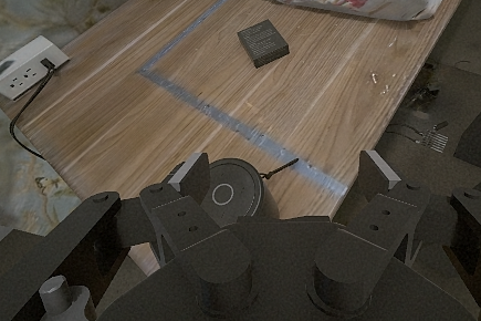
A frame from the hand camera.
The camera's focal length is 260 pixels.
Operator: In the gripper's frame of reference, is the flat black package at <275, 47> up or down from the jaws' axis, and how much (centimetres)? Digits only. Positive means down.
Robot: -6.7
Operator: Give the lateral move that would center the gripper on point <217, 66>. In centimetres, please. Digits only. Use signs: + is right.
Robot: -12.7
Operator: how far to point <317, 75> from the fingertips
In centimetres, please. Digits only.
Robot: 31.8
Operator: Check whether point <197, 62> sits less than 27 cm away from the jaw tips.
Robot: No.
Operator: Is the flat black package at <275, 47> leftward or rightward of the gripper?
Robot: left
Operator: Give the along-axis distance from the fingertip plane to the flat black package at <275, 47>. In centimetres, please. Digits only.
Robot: 35.0
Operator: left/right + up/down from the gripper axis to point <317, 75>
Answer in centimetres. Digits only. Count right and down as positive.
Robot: 5.9, -2.0
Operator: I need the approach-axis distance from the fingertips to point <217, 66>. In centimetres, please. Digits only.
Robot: 36.9
